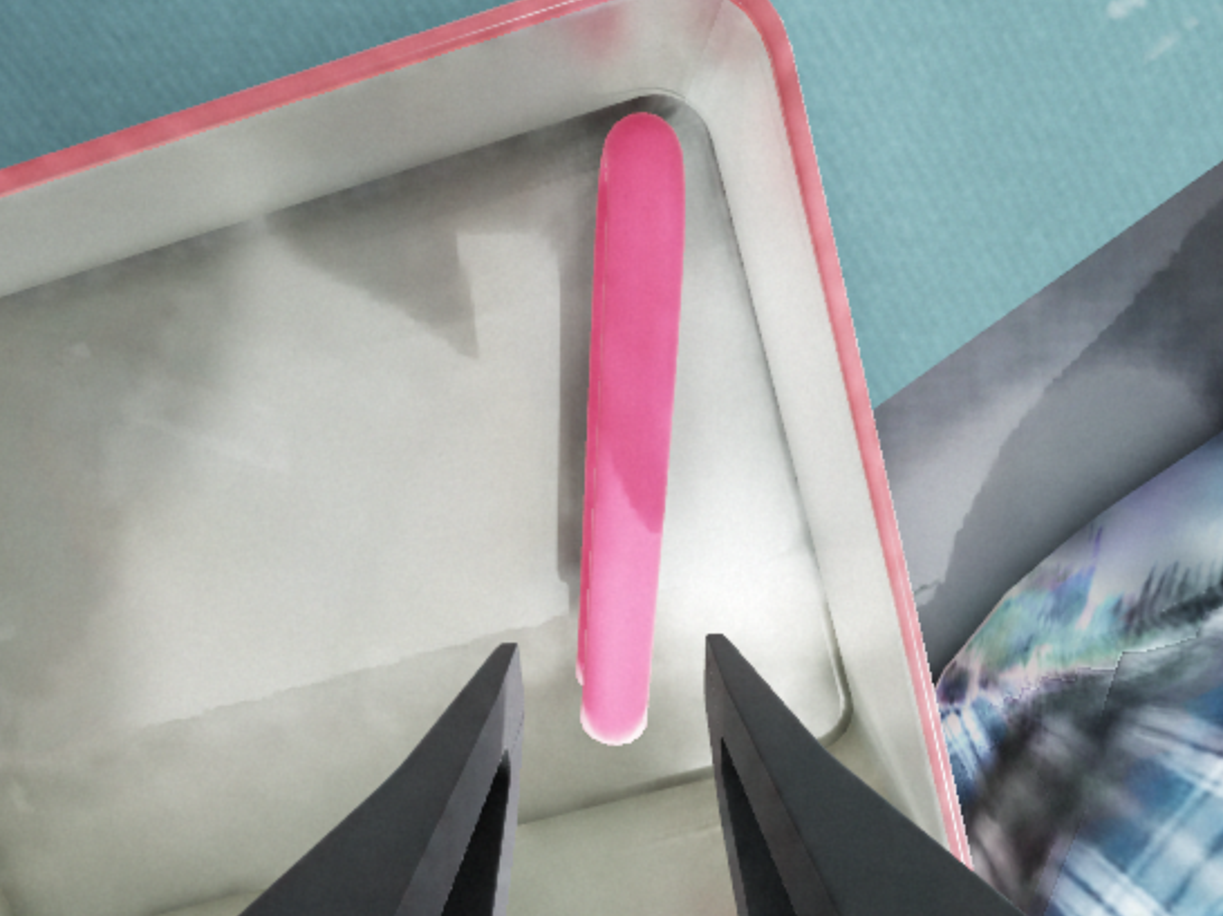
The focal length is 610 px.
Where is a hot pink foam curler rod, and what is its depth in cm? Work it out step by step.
Position in the image: (626, 505)
Edges: (610, 743), (647, 114)
Size in pixels = sqrt((647 - 610)^2 + (743 - 114)^2) = 630 px
Physical size ≈ 12.5 cm
Distance = focal length * physical size / size in pixels = 610 * 12.5 / 630 = 12.1 cm
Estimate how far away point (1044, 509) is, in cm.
15.3
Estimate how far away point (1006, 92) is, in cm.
13.5
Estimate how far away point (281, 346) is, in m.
0.145
